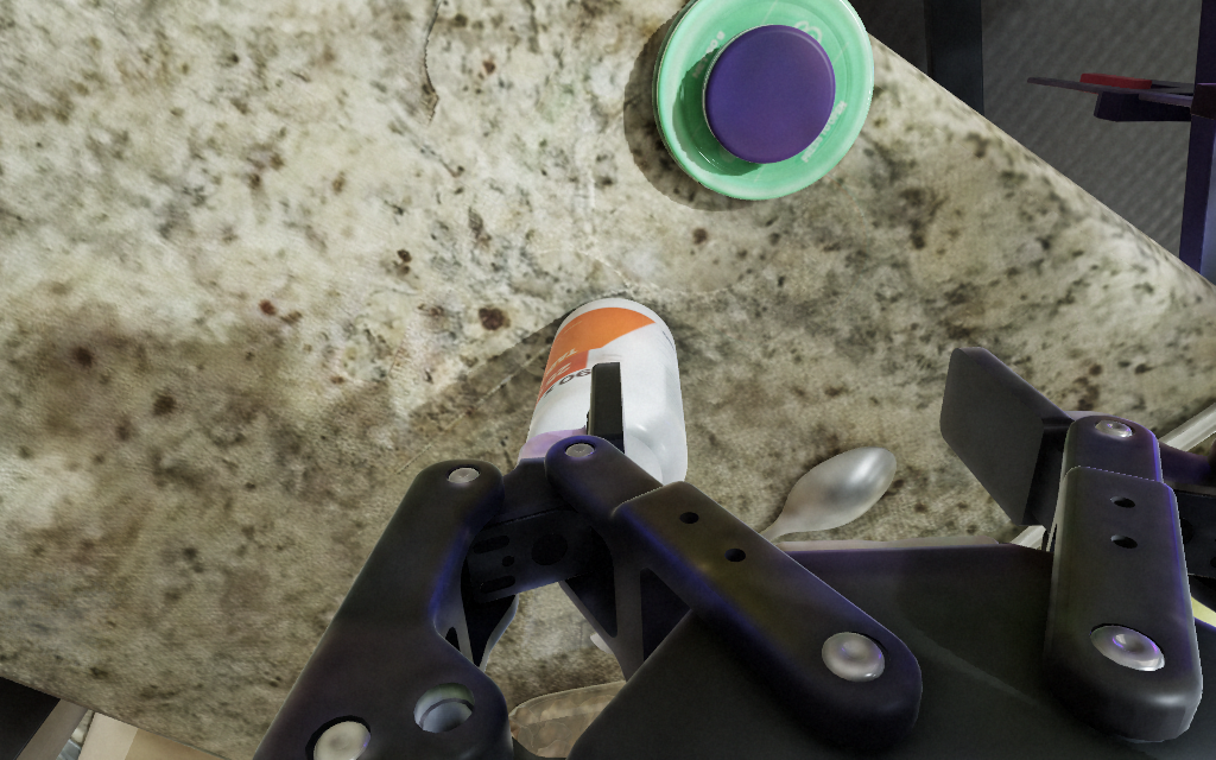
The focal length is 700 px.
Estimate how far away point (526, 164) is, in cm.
25.5
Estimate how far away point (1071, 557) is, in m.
0.08
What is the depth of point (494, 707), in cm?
7.0
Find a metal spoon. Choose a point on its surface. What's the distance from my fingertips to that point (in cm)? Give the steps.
Where the fingertips would meet: pixel (774, 380), depth ≈ 16.6 cm
Metal spoon: pixel (828, 506), depth ≈ 30.3 cm
Ahead = object depth - fingertip depth = 30.3 - 16.6 = 13.7 cm
Right of the fingertips ≈ 5.6 cm
Down from the fingertips ≈ 5.5 cm
Straight-line distance = √(ahead² + right² + down²) = √(13.7² + 5.6² + 5.5²) = 15.8 cm
